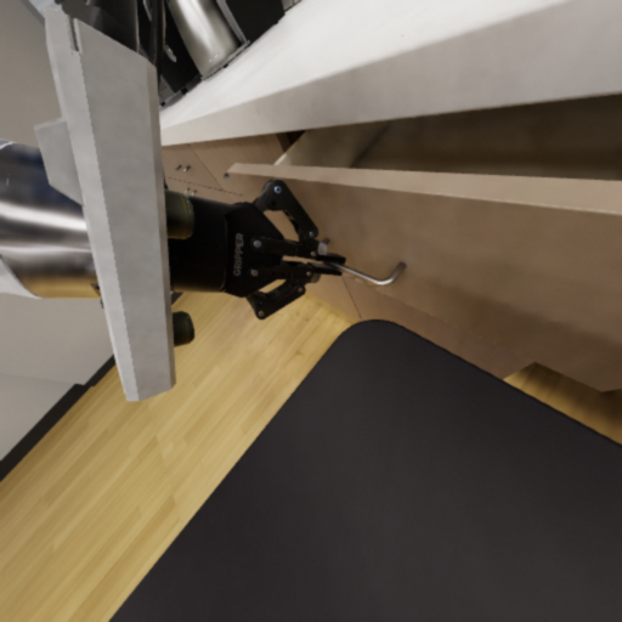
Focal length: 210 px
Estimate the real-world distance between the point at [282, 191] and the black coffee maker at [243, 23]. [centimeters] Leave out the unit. 79.8
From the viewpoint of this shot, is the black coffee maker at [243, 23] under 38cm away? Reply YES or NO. NO
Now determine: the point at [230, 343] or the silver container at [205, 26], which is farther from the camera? point at [230, 343]
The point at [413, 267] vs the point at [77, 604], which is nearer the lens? point at [413, 267]
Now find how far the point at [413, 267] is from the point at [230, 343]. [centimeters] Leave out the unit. 126.1
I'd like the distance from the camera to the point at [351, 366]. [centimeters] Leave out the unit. 8.8
